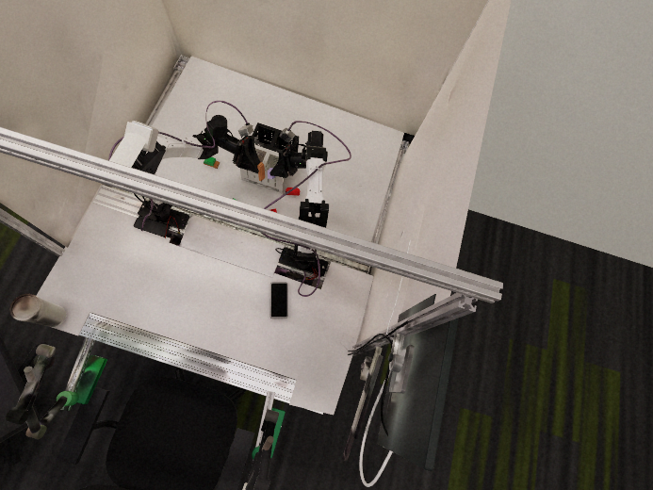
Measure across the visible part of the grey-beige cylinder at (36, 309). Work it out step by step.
Physical size: about 18.7 cm
Edge pixels: (10, 304), (65, 315)
Size in pixels = sqrt((65 - 10)^2 + (315 - 304)^2) = 56 px
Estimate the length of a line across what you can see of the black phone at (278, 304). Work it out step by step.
Physical size: about 15.1 cm
Edge pixels: (278, 281), (278, 318)
Size in pixels = 318 - 281 = 37 px
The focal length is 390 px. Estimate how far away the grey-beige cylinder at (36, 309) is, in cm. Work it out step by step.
Depth = focal length * physical size / size in pixels = 390 * 18.7 / 56 = 130.2 cm
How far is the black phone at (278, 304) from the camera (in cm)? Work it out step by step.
Depth = focal length * physical size / size in pixels = 390 * 15.1 / 37 = 159.2 cm
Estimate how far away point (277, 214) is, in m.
0.612
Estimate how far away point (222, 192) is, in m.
1.692
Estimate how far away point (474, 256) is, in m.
2.600
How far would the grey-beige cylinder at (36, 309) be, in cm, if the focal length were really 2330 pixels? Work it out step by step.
Depth = focal length * physical size / size in pixels = 2330 * 18.7 / 56 = 778.1 cm
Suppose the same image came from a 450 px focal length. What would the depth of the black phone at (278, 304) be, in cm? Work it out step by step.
Depth = focal length * physical size / size in pixels = 450 * 15.1 / 37 = 183.6 cm
